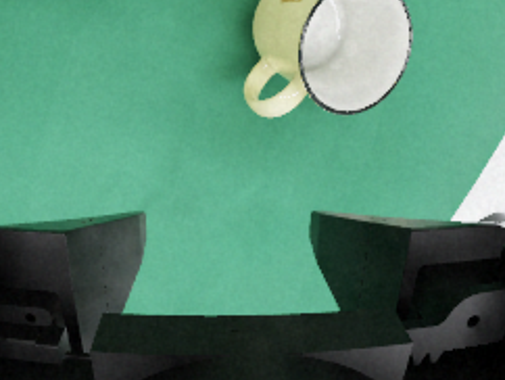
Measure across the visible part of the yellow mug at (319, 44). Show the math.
Real size: about 11.6 cm
Opposite edges: (255, 44), (410, 44)
Apparent size = 410 - 255 = 155 px
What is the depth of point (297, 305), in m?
0.517
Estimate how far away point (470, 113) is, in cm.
49.9
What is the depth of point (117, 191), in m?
0.384
